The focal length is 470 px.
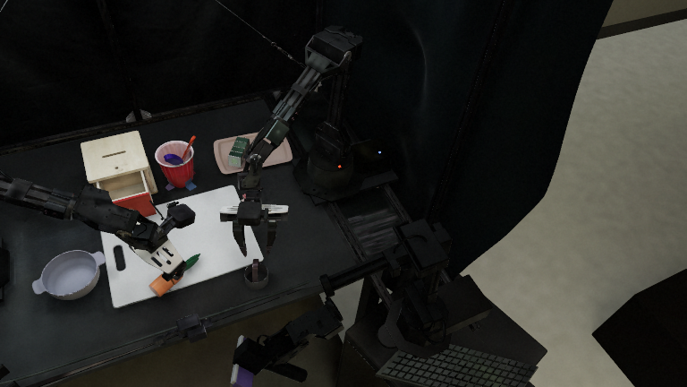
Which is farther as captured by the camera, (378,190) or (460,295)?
(378,190)

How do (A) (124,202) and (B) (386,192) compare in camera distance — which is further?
(B) (386,192)

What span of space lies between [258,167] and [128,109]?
0.69 meters

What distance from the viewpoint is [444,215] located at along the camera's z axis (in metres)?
1.15

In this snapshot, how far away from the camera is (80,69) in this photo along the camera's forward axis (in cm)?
132.0

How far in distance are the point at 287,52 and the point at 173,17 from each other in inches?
15.14

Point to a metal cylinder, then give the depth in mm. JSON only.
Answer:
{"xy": [254, 268], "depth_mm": 1107}

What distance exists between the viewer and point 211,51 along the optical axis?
1.46 metres

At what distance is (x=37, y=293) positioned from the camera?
1046mm

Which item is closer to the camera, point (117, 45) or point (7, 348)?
point (7, 348)

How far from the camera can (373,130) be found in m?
1.51

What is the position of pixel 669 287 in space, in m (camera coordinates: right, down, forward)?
(1.212, 0.347, 1.761)

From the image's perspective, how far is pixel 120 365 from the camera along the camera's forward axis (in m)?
1.74

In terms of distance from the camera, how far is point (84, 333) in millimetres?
1048

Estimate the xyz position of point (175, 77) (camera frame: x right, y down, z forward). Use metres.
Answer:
(-0.519, -0.358, 1.465)

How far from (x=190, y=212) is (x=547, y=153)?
734mm

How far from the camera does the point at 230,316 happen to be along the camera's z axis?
3.627 feet

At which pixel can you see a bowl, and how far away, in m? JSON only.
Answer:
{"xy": [70, 270], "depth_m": 1.139}

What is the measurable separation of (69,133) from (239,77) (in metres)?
0.54
